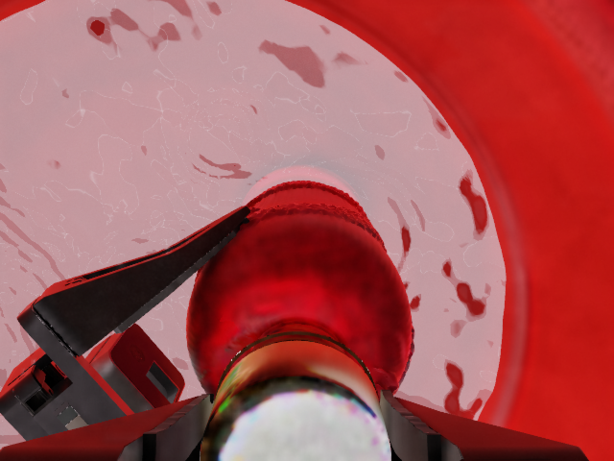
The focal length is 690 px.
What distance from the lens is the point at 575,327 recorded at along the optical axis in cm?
30.9

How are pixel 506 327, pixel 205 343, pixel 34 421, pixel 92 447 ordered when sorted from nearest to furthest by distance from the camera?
pixel 92 447 → pixel 34 421 → pixel 205 343 → pixel 506 327

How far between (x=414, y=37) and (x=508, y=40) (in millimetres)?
58

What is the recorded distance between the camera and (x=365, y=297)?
222 millimetres

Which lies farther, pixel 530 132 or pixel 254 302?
pixel 530 132

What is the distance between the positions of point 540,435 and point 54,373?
22.7 centimetres

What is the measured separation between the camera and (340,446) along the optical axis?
16.3cm

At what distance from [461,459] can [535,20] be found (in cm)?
16.5

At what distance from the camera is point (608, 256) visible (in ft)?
0.90

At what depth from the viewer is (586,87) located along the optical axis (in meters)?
0.23

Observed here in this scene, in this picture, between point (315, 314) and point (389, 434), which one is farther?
point (315, 314)

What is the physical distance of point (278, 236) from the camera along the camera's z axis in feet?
0.75

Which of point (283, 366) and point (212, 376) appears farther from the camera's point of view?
point (212, 376)

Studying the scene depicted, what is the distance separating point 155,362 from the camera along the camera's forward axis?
1.048ft

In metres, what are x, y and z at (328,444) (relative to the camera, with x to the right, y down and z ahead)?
(0.005, 0.051, 0.162)

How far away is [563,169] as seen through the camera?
27.6cm

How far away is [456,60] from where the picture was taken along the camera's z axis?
28.8cm

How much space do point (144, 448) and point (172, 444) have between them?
0.01m

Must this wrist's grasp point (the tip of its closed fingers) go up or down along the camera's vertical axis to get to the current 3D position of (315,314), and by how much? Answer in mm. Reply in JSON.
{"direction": "up", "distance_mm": 24}

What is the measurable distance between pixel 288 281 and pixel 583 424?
0.17 m

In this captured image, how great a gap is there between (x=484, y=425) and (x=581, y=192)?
0.17 m

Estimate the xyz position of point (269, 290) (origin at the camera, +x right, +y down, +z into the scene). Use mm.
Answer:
(-12, 19, 218)

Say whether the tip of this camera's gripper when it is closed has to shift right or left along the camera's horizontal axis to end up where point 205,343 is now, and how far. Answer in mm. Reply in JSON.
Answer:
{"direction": "left", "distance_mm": 31}

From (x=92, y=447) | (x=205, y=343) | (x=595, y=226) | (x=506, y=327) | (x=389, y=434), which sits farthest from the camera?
(x=506, y=327)

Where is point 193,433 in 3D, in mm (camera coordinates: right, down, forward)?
(-25, 45, 154)

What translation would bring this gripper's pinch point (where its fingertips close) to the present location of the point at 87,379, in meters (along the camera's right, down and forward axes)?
(-0.063, -0.006, 0.016)

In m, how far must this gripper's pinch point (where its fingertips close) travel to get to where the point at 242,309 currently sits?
0.04
